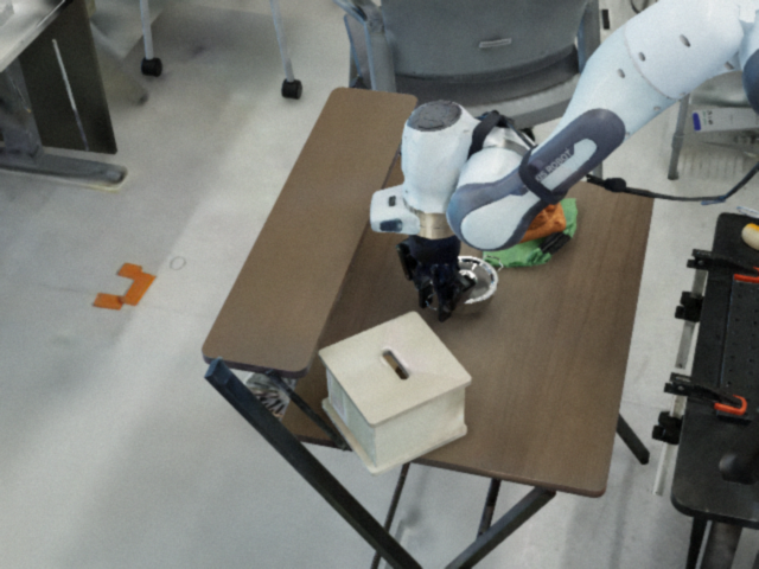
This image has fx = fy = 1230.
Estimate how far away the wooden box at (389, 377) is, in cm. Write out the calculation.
Physical size: about 18.2 cm
Edge pixels: (367, 330), (425, 454)
Size in the image = sqrt((425 - 367)^2 + (454 - 330)^2) = 137 px
Distance from the camera = focal length * physical size / size in the image = 1230 * 18.2 / 137 = 163.4 cm
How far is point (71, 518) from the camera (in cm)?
244.9
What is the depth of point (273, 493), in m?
2.48
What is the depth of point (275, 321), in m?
1.66
